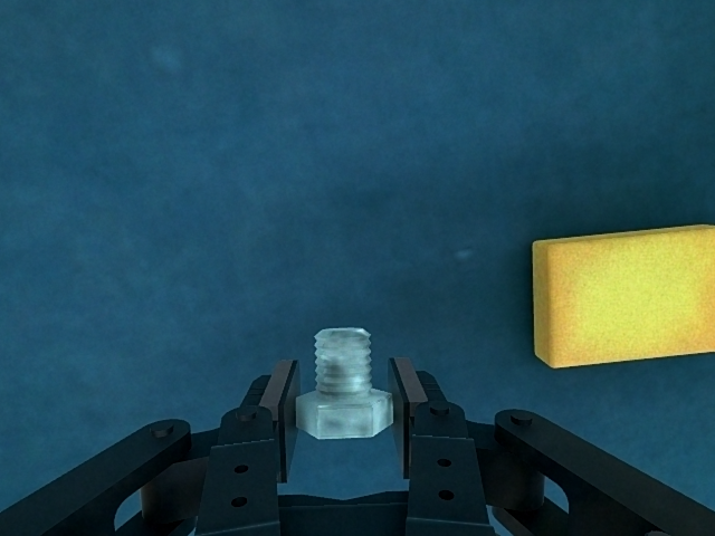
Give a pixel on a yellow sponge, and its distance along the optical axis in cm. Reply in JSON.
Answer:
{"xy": [579, 324], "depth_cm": 23.5}

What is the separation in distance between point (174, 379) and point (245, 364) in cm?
3.8

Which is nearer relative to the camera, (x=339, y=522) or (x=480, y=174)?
(x=339, y=522)

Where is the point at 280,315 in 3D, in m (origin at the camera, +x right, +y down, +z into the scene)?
(-0.041, 0.025, 0.243)

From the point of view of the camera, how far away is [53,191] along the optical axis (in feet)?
0.731

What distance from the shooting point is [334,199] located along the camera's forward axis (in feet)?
0.769

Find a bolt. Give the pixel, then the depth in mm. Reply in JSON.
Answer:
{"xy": [341, 383], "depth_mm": 136}

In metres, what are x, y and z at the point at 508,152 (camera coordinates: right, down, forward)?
(0.079, -0.061, 0.237)

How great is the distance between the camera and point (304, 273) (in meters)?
0.240

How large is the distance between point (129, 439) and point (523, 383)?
219 mm

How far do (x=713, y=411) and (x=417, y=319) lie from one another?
19.3cm

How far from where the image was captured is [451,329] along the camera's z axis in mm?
252

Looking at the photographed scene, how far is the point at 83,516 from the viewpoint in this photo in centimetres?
7.9

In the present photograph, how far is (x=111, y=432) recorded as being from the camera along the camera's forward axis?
24.7 cm

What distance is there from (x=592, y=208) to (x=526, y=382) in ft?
0.341

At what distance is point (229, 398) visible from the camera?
0.815 feet

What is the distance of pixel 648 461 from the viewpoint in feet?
0.908

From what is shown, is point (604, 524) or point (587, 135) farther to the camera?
point (587, 135)
